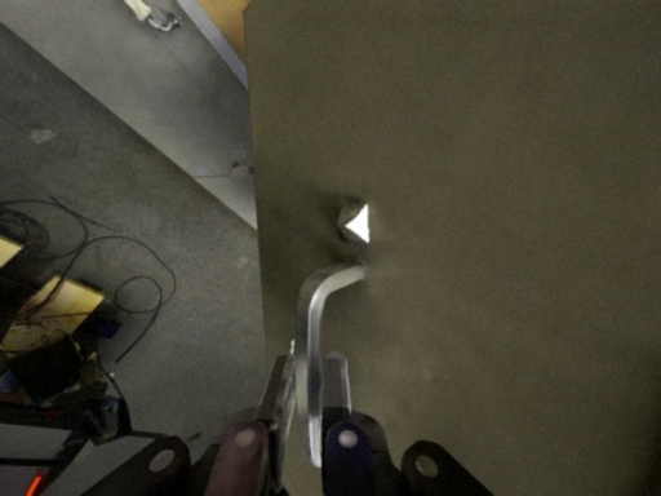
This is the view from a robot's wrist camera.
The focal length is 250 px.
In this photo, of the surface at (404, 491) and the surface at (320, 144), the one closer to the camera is the surface at (404, 491).
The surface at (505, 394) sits 7.4 cm from the camera.
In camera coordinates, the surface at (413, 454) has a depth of 6.4 cm.
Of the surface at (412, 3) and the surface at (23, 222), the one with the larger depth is the surface at (23, 222).
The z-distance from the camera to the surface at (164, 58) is 38.0 cm.
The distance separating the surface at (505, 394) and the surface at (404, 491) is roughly 3.9 cm.
